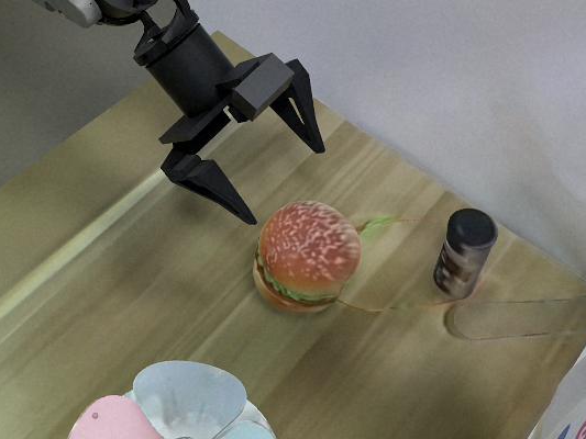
| proximity winner the spot at pixel (174, 404) vs the black capped spice jar at (456, 277) | spot at pixel (174, 404) |
| farther object (the spot at pixel (42, 120) | the burger at (286, 254)) | spot at pixel (42, 120) |
| farther from lens, the spot at pixel (23, 15) or the spot at pixel (147, 380) | spot at pixel (23, 15) |
| depth margin the spot at pixel (25, 21) over the spot at pixel (274, 64) (mm) | 1375 |
| lens-to-spot at pixel (21, 133) distance (mm) | 1862 |
